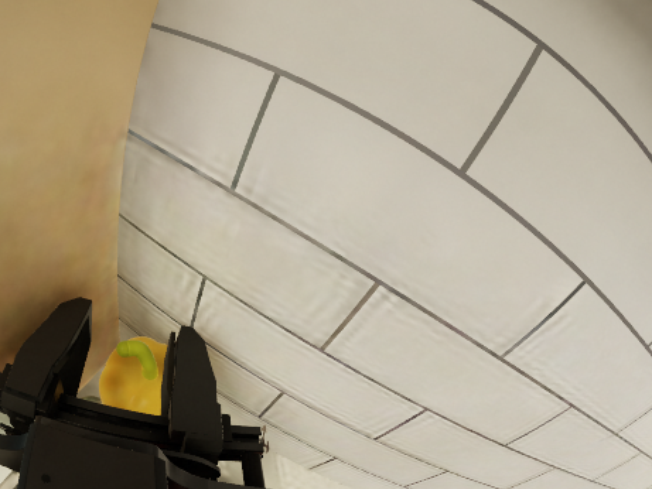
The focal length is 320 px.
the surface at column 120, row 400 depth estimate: 0.103 m
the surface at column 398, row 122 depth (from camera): 0.068 m
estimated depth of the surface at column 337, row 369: 0.112 m
